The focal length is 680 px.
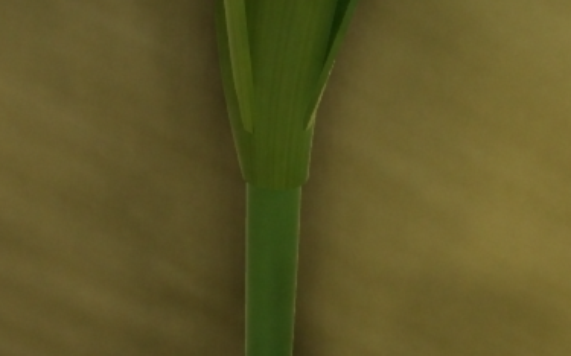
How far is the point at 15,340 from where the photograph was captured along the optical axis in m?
0.09

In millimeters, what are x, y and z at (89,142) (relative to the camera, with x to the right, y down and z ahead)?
(-23, -4, 77)

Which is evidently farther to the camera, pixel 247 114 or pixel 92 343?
pixel 92 343

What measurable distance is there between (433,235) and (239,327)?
0.03m

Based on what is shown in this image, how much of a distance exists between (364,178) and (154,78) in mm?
27

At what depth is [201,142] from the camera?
0.08m

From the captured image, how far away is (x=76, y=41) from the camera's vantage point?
0.07 metres

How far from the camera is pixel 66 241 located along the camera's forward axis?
0.08 m

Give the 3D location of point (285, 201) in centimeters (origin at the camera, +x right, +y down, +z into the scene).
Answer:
(0.0, 0.2, 6.3)

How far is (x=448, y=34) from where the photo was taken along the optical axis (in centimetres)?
7.5

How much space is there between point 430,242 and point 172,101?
0.04 m

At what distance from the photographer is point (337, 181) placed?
0.08 meters

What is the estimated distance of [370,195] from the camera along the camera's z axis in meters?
0.08

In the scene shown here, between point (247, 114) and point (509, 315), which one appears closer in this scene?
point (247, 114)

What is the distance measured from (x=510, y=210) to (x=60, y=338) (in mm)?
60

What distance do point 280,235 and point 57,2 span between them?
0.03m

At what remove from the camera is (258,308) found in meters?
0.07

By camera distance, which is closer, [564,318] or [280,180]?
[280,180]

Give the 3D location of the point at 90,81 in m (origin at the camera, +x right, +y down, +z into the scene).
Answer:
(-0.022, -0.011, 0.074)

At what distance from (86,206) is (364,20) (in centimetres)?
3.9

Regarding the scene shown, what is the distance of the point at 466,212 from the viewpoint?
0.275ft
